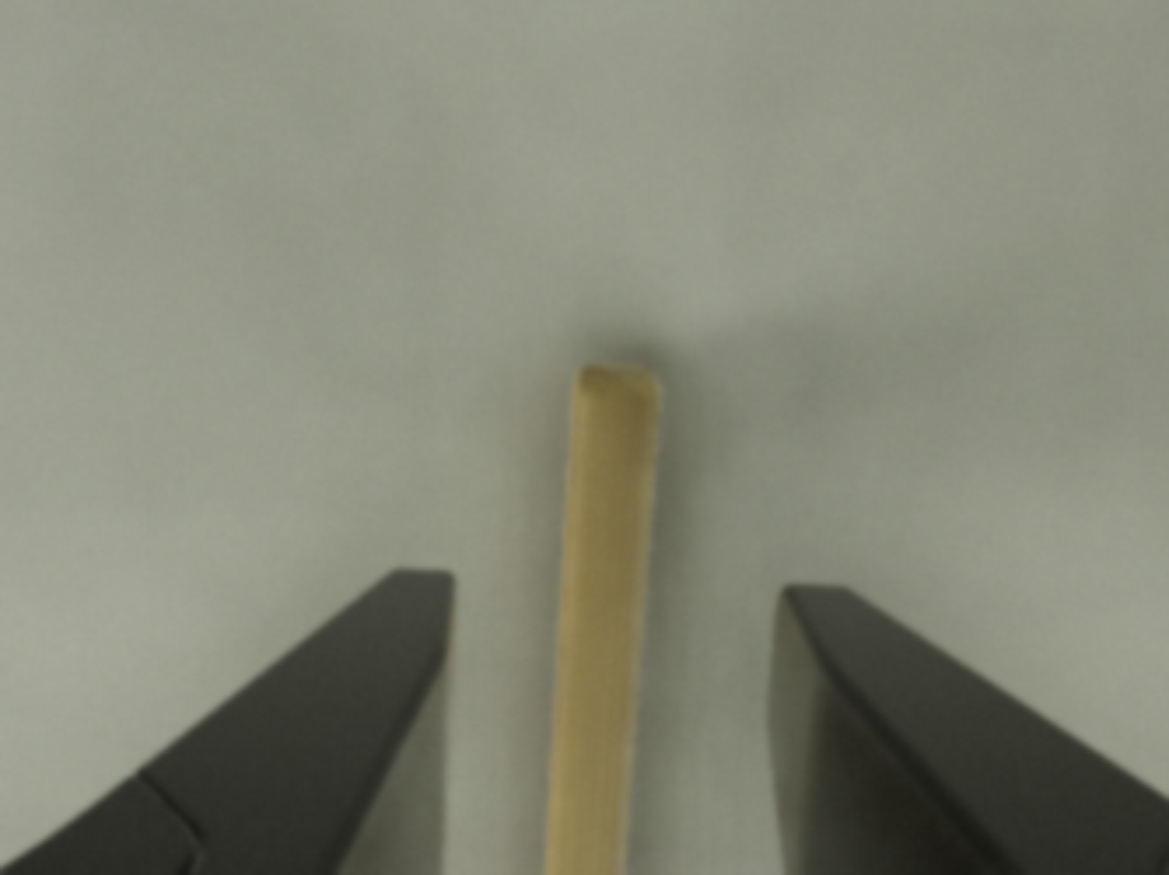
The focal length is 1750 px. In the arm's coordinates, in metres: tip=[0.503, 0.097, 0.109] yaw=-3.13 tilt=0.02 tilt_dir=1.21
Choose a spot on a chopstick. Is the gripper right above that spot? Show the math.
Chopstick: pixel (617, 561)
Spot straight below the gripper: (606, 582)
Offset right in the image ≈ 0.001 m
Offset up in the image ≈ 0.001 m
Image right, in the arm's axes = (cos(yaw), sin(yaw)) = (cos(-3.13), sin(-3.13)) = (-1.000, -0.012)
Image up, in the arm's axes = (-sin(yaw), cos(yaw)) = (0.012, -1.000)
Move = offset right * image right + offset up * image up = 0.001 * (-1.000, -0.012) + 0.001 * (0.012, -1.000) = (-0.001, -0.001) m
Target = tip + move = (0.503, 0.097) + (-0.001, -0.001) = (0.502, 0.096) m
Distance to move = sqrt((-0.001)^2 + (-0.001)^2) = 0.001 m
Lined up (within 0.02 m)? 0.001 < 0.02, so yes
